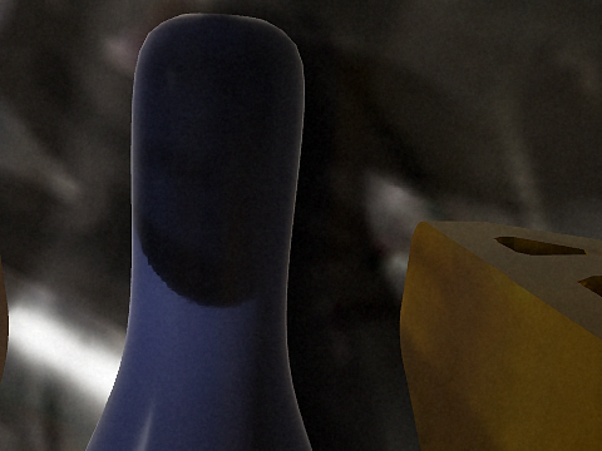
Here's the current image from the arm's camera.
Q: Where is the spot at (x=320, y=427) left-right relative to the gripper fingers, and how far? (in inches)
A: right by 0.6
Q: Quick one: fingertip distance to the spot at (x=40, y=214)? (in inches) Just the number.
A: 1.9
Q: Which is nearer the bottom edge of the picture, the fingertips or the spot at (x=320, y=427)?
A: the spot at (x=320, y=427)
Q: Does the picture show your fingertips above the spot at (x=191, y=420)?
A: yes
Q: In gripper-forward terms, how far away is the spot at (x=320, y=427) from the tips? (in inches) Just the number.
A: 0.7
